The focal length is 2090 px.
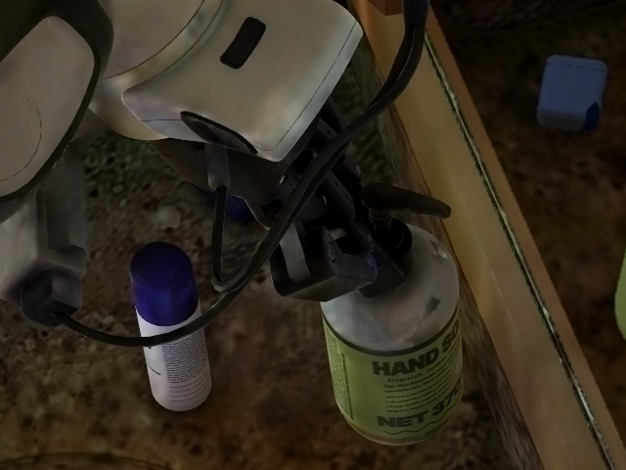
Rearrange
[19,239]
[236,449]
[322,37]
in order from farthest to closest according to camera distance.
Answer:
1. [236,449]
2. [19,239]
3. [322,37]

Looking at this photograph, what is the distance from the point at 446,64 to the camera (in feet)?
3.776

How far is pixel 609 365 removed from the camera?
0.970 m

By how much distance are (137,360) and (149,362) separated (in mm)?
52

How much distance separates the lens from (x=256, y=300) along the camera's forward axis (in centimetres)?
126.0

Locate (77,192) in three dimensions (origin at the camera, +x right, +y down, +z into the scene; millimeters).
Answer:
(-96, -17, 855)

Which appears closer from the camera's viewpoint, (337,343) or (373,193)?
(373,193)

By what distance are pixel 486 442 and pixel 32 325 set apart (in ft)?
0.927

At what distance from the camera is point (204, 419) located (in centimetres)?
121.2

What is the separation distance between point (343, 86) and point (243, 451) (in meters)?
0.279

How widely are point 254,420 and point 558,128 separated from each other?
334mm

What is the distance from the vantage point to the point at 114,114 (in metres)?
0.825

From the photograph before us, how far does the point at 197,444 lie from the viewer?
120.2 centimetres

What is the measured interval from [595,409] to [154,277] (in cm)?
25.6

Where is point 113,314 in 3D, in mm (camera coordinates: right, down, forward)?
(-120, 48, 1259)

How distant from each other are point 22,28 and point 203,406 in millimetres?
525

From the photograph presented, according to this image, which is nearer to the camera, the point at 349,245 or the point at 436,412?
the point at 349,245

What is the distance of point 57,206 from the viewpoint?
847 mm

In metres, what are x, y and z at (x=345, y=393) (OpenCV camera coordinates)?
(0.017, 0.080, 1.053)

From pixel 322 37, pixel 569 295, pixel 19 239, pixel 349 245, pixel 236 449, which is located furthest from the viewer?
pixel 236 449

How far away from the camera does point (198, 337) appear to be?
3.844 feet

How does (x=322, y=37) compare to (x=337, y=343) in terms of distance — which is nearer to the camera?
(x=322, y=37)

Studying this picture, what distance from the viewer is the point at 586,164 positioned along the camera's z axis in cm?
92.3
